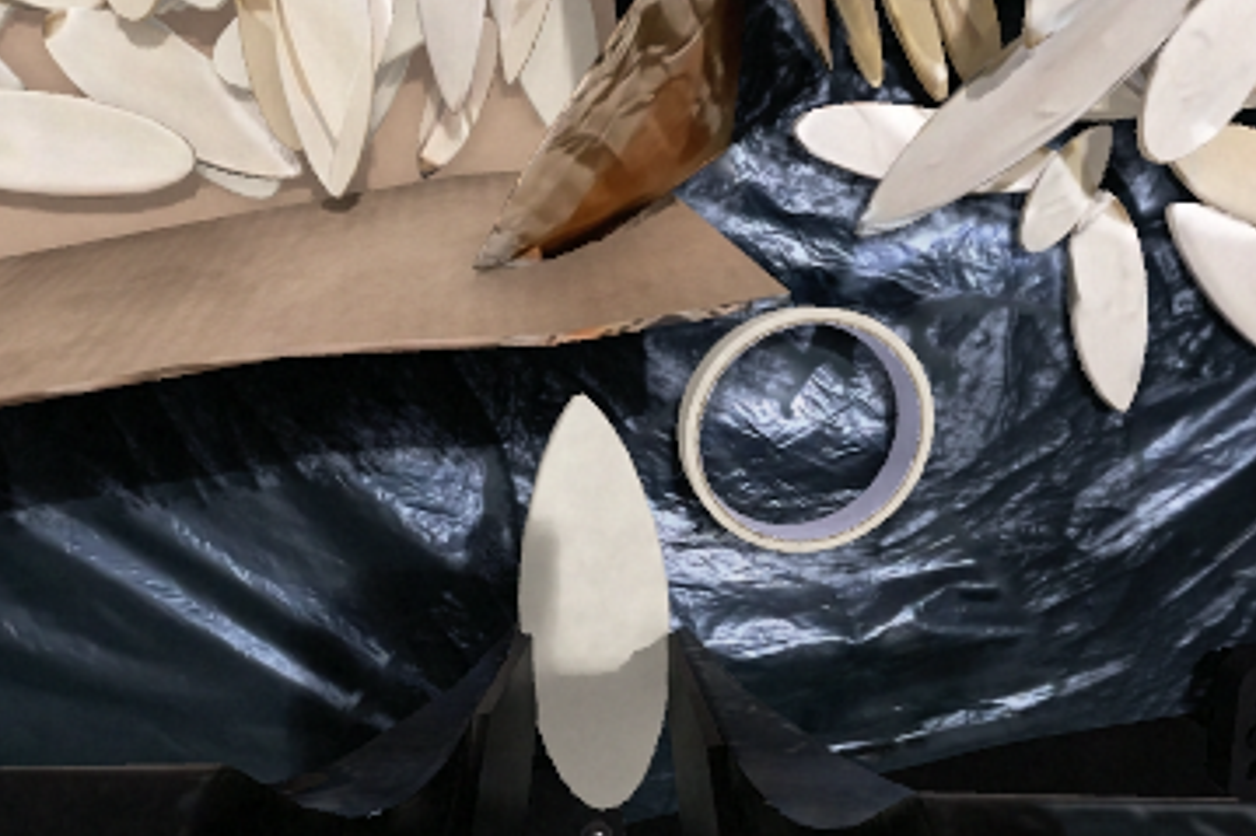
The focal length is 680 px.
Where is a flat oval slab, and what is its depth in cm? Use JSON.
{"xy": [117, 68], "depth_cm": 22.2}
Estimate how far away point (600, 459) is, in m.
0.13
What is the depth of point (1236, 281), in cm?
25.0
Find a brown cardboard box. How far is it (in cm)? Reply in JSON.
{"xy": [131, 285], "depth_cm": 20.4}
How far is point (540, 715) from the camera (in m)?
0.14
